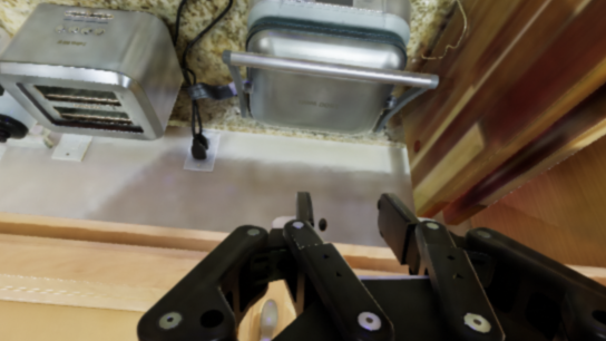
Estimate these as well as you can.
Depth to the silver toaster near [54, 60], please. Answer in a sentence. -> From the lens, the silver toaster near [54, 60] is about 20.3 inches away.
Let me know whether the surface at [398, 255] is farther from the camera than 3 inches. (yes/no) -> yes
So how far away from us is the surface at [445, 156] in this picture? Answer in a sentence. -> In this image, the depth of the surface at [445, 156] is roughly 21.8 inches.
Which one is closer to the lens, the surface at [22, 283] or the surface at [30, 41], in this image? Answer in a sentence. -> In the comparison between the surface at [22, 283] and the surface at [30, 41], the closer to the camera is the surface at [22, 283].
